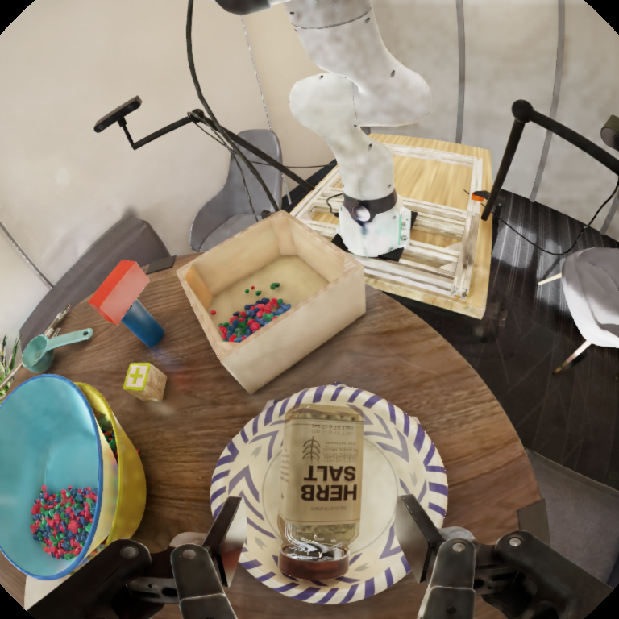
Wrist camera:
Report the depth value at point [529, 522]. Give it in m. Reply in plain English. From the lens, point [529, 522] is about 0.123 m away.
Determine the distance from the chair at [597, 304] to the teal measuring scoop at [39, 355]. Give it in m. Reply in plain English. From the chair at [597, 304] to the teal measuring scoop at [39, 355] it is 1.947 m.
I want to know how far point [284, 305] is from the blue block at [153, 330]. Give it in m. Reply in plain English. A straight line from point [284, 305] to the blue block at [153, 330] would be 0.152 m long.
In three-dimensional space, how far apart are the red block at [106, 299] and the glass jar at [335, 513] (m)? Reply in plain English. The straight-line distance between the red block at [106, 299] and the glass jar at [335, 513] is 0.256 m.
Please identify which of the glass jar at [335, 513] and the wooden box at [326, 294] is nearest the camera. Reply in plain English. Between the glass jar at [335, 513] and the wooden box at [326, 294], the one more in the foreground is the glass jar.
Camera-to-blue block at [153, 330] range (m)? Reply in plain English. The blue block at [153, 330] appears at a camera distance of 0.284 m.
Please tell me the depth of the teal measuring scoop at [39, 355] as seen from the camera. Give it in m. Reply in plain English. From the lens, the teal measuring scoop at [39, 355] is about 0.310 m away.
